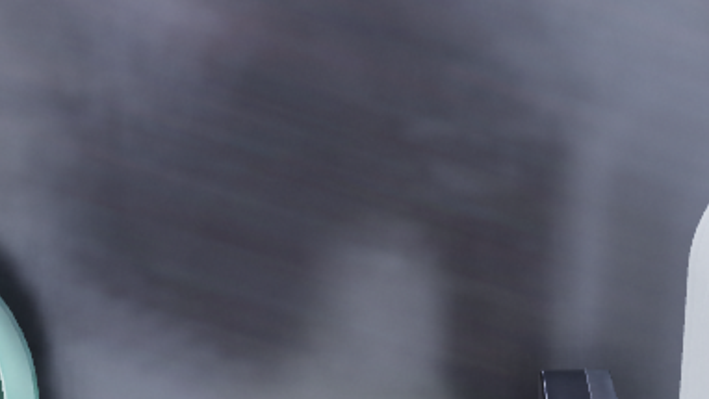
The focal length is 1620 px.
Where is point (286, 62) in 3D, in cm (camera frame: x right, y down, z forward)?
(-0.7, -1.4, 16.8)

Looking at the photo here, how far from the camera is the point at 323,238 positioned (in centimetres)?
17.3

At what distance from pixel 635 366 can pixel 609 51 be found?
3.6cm

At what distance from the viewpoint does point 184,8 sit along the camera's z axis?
0.166 metres

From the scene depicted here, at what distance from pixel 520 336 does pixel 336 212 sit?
0.082 feet

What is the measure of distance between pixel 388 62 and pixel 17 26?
38 millimetres

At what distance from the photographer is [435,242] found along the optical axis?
0.573ft

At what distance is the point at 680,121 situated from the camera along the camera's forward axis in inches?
6.86

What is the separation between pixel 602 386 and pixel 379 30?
1.69 inches

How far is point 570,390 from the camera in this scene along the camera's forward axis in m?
0.159

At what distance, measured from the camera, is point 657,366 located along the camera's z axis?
18.1cm

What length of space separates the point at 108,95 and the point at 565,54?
1.89 inches

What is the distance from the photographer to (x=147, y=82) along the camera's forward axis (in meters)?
0.167

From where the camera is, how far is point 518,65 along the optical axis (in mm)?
171

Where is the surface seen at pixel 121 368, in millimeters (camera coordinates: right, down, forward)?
(-25, 18, 175)

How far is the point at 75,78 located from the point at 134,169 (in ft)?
0.037

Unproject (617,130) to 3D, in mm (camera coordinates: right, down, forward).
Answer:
(28, -7, 174)

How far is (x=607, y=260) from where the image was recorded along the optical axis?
0.177 metres
